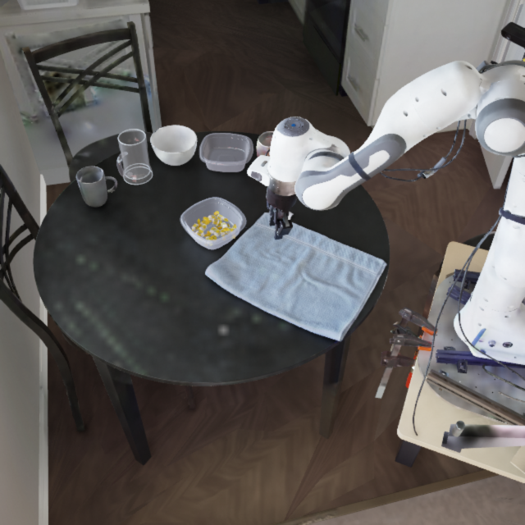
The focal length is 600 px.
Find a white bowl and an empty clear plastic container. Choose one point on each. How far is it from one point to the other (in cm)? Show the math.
White bowl: at (175, 150), depth ≈ 208.7 cm
Empty clear plastic container: at (231, 147), depth ≈ 210.3 cm
Difference across the image ≈ 19.5 cm
Depth difference = 210.3 - 208.7 = 1.6 cm
Total distance = √(difference across the image² + depth difference²) = √(19.5² + 1.6²) = 19.6 cm
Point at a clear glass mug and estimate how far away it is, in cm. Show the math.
Pixel: (135, 174)
Opposite edges: (127, 129), (137, 184)
Apparent size = √((137 - 127)² + (184 - 129)²) = 56 px
True size ≈ 17.8 cm
Depth = focal length · true size / apparent size = 600 · 17.8 / 56 = 190.7 cm
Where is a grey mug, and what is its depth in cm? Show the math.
Pixel: (92, 180)
Opposite edges: (77, 173), (107, 196)
Apparent size = √((107 - 77)² + (196 - 173)²) = 38 px
True size ≈ 11.4 cm
Depth = focal length · true size / apparent size = 600 · 11.4 / 38 = 180.0 cm
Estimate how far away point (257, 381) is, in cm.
231.7
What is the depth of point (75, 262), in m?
1.728
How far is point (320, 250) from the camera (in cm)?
176.3
